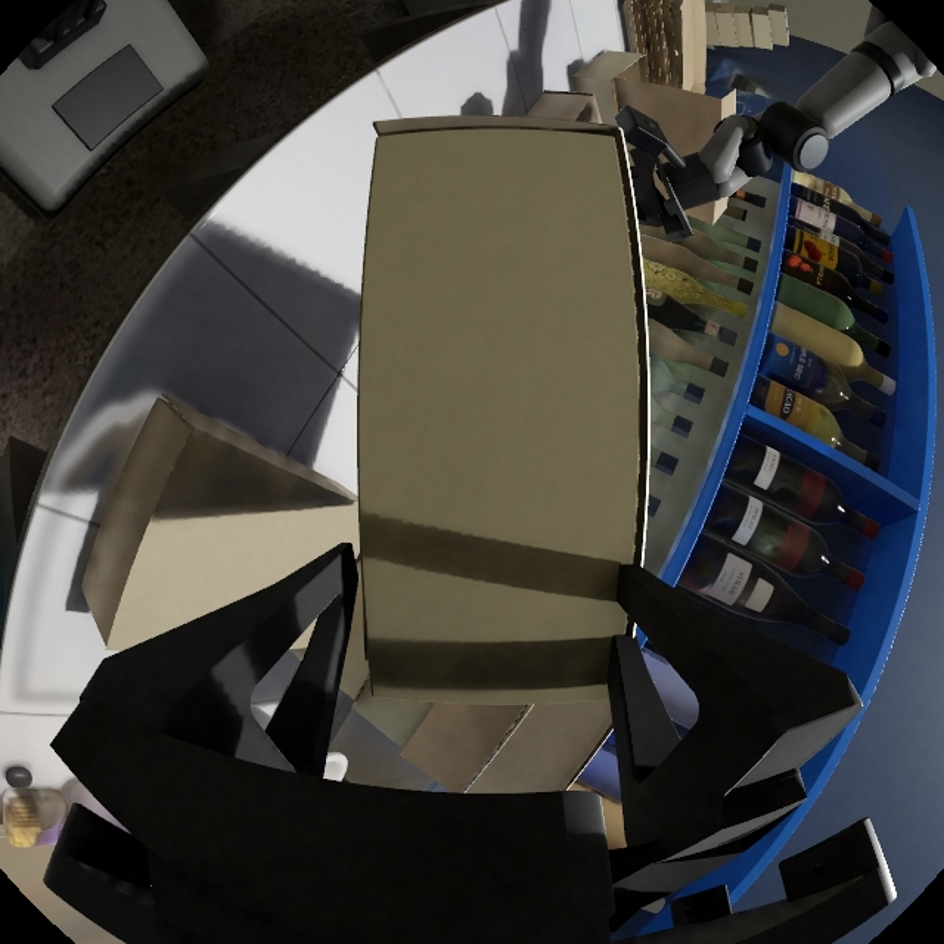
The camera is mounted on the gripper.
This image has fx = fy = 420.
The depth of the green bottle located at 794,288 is 586 millimetres.
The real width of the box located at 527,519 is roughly 70 millimetres.
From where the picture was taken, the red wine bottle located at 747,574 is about 492 millimetres away.
